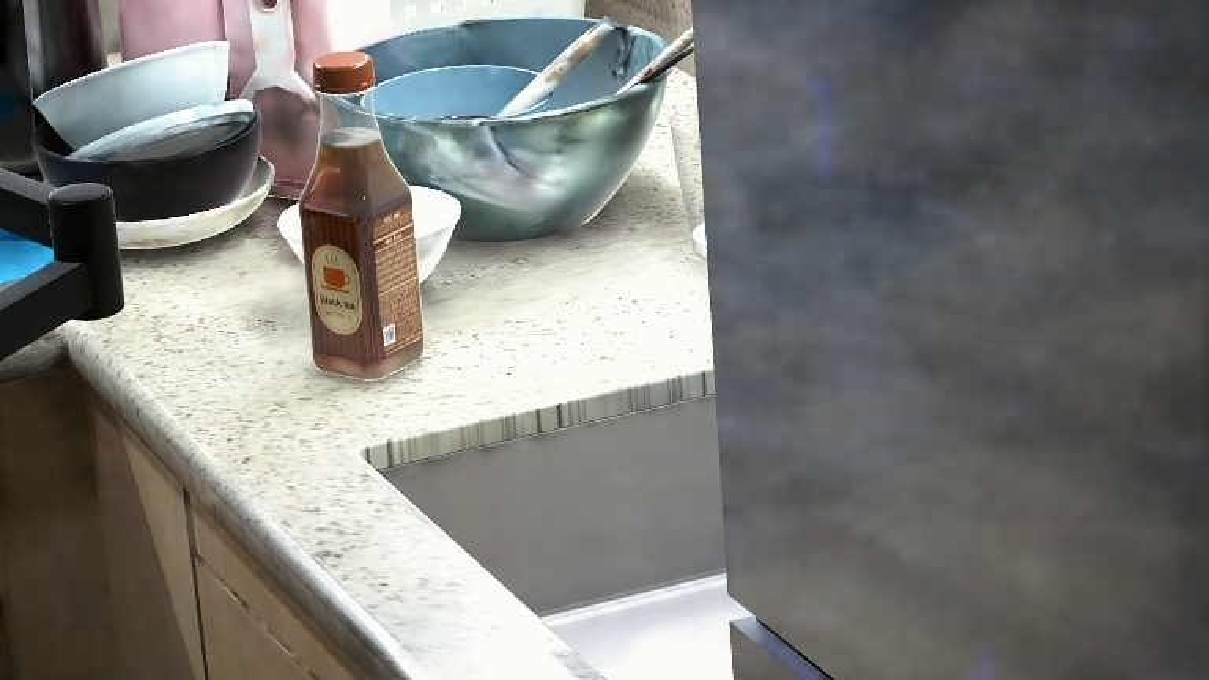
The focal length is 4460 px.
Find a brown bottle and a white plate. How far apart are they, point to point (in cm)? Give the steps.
Brown bottle: at (356, 303), depth ≈ 296.3 cm
White plate: at (260, 177), depth ≈ 333.0 cm
Gap across the image ≈ 13.4 cm
Depth gap = 333.0 − 296.3 = 36.7 cm
Total distance = √(gap across the image² + depth gap²) = √(13.4² + 36.7²) = 39.1 cm
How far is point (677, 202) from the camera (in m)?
3.289
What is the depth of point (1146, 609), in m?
1.482
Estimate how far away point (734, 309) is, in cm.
174.8
